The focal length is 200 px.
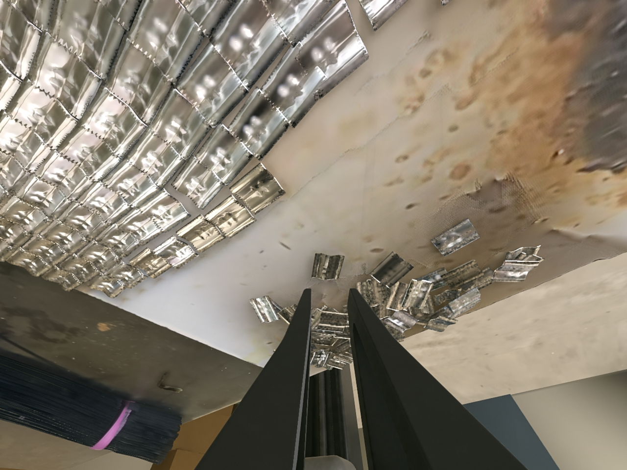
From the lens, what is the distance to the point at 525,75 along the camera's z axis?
0.205 ft

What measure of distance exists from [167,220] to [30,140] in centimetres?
4.9

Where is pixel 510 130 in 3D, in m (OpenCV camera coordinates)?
(0.070, -0.037, 0.071)

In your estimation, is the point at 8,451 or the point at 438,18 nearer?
the point at 438,18

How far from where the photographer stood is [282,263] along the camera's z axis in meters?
0.108

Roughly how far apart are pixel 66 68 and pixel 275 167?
67mm

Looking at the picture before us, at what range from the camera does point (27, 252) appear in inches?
4.00

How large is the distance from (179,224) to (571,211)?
0.178 meters

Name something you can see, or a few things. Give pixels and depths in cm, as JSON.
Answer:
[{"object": "silver clip", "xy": [116, 181], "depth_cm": 8.0}, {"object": "metal clip", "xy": [469, 274], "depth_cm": 10.8}]

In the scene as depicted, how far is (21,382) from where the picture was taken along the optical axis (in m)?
0.213

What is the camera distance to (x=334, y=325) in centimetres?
12.7

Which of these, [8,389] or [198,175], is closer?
[198,175]

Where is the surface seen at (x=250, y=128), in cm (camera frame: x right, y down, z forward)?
(-2.2, -3.7, 7.0)

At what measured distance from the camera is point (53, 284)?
0.158 meters

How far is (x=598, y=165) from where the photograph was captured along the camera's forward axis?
78mm

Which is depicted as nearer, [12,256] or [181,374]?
[12,256]

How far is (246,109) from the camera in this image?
0.066 metres

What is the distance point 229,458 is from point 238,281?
8.6 centimetres
